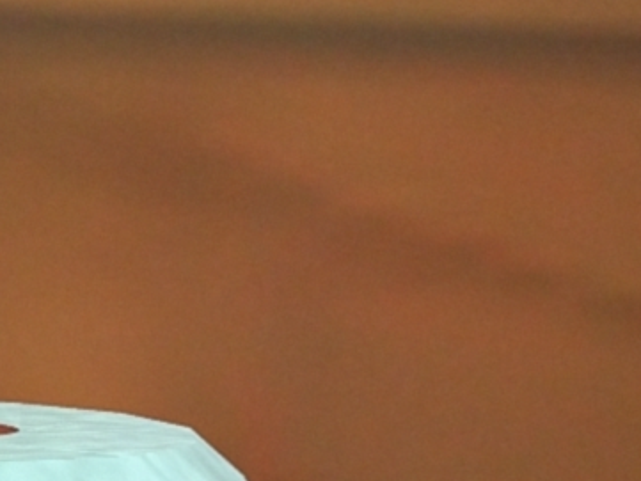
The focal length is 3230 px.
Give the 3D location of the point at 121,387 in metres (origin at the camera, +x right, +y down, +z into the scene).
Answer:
(-0.050, 0.037, 0.804)

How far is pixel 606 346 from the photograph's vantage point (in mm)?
837

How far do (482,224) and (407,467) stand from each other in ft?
0.21

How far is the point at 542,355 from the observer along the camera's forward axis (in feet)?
2.73

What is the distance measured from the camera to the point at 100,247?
80.1cm

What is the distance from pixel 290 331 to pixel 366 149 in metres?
0.05

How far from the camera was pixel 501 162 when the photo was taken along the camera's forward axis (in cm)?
82.7

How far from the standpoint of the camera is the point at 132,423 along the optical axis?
401 mm

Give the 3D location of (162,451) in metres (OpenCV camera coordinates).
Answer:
(-0.018, 0.025, 0.375)

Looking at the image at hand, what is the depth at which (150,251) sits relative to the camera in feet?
2.64

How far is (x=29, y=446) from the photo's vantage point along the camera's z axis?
373mm

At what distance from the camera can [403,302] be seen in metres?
0.82

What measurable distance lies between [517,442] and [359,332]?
51 millimetres

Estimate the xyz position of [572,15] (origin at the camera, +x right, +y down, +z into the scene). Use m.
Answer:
(0.064, -0.058, 0.829)

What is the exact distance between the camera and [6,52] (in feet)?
2.60
